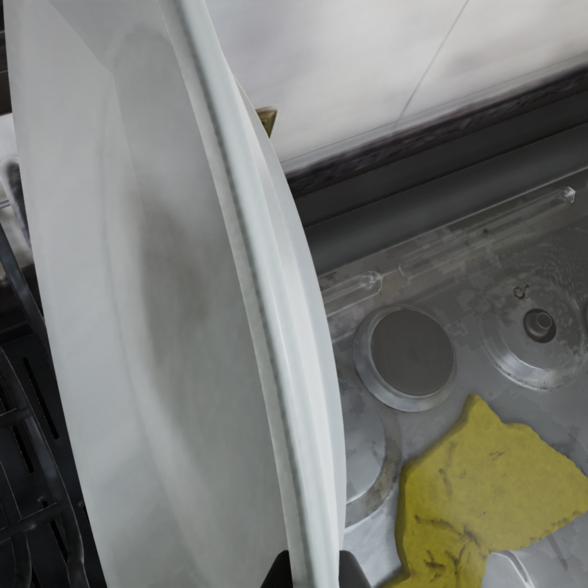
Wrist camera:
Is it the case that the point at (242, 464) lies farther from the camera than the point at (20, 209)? No
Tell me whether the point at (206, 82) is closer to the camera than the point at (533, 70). Yes
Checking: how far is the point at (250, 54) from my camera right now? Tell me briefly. The depth of the point at (250, 54) is 43.5 cm.
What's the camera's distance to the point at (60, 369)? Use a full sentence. From the look of it, the point at (60, 369) is 27.8 cm from the camera.
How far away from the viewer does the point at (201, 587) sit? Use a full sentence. Relative to the camera, the point at (201, 587) sits at a depth of 20.4 cm.
